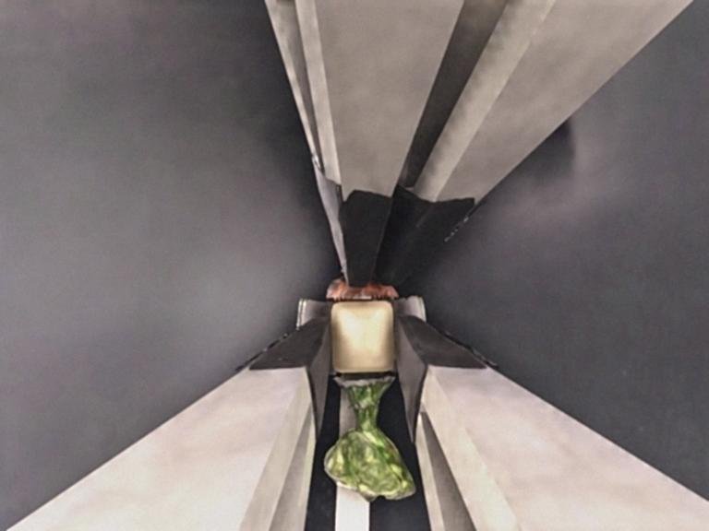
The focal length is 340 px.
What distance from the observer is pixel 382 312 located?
8.3 cm

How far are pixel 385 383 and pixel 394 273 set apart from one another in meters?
0.03

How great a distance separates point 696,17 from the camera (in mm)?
109

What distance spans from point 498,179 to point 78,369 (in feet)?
0.39

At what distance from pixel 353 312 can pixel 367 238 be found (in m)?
0.02

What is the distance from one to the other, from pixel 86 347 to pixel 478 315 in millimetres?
111

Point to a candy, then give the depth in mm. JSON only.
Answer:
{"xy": [387, 475], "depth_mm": 79}

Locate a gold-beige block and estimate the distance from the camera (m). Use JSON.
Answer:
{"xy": [366, 335], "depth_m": 0.081}

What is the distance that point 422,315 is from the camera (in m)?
0.09

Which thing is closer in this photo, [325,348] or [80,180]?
[325,348]

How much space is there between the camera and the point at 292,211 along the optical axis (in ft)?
0.33

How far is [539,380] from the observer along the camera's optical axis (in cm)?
9.5

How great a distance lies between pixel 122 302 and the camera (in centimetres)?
9.6

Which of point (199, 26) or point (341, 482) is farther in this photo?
point (199, 26)

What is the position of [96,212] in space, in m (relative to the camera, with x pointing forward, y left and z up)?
(0.100, 0.076, 0.016)

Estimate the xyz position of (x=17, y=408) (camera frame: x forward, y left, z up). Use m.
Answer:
(0.093, 0.092, -0.039)

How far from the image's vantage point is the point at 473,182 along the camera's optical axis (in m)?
0.07

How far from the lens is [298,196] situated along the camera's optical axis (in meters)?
0.10
